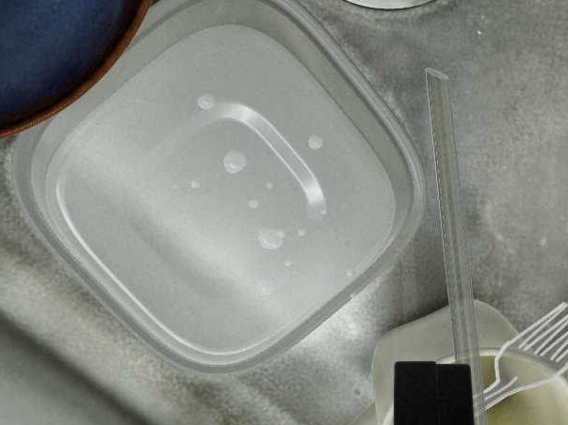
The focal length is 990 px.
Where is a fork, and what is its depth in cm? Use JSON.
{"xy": [516, 368], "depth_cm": 41.0}
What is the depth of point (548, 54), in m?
0.492
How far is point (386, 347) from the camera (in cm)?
47.7
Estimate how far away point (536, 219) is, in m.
0.512
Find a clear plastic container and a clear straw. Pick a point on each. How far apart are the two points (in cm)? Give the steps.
Clear plastic container: pixel (229, 149), depth ≈ 43.0 cm
Clear straw: pixel (450, 195), depth ≈ 41.8 cm
Offset across the image ≈ 9.8 cm
Depth offset = 43.0 − 41.8 = 1.2 cm
Straight-line distance = √(offset across the image² + depth offset²) = √(9.8² + 1.2²) = 9.9 cm
